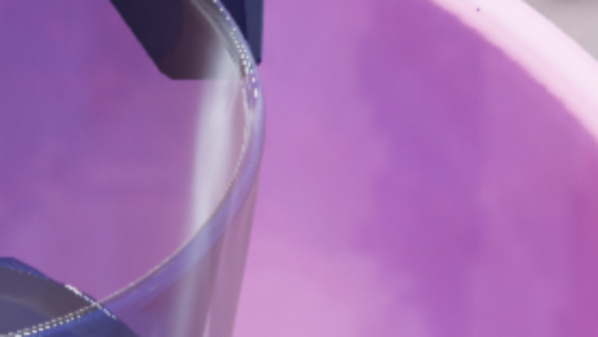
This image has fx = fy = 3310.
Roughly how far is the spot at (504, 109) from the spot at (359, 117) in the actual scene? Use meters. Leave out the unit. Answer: 0.027
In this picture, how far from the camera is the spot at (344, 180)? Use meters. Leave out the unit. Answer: 0.461
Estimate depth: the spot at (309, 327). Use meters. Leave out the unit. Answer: 0.478
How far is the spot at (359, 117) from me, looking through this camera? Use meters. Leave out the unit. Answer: 0.455
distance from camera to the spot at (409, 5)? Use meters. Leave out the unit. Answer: 0.441
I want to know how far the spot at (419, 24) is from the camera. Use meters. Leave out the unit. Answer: 0.441
